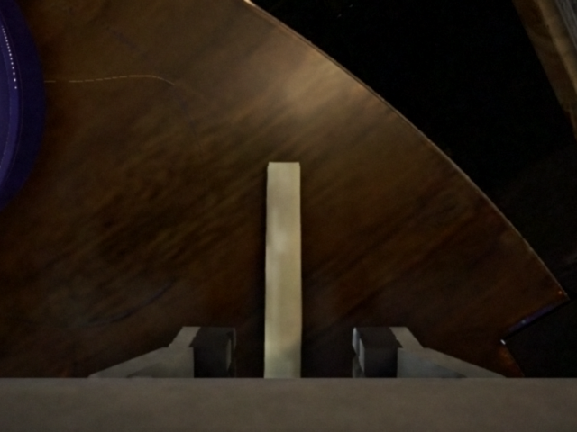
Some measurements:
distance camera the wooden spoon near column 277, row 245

Roughly 12.3cm.

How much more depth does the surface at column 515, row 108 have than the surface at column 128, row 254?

103.6cm.

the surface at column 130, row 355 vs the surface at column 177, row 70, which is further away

That's the surface at column 130, row 355.

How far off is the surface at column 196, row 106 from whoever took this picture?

That's 11.8cm.

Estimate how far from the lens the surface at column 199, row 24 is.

Roughly 11.3cm.

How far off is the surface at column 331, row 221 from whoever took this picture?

12.6cm.

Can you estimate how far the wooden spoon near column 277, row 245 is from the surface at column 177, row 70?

Around 5.8cm.

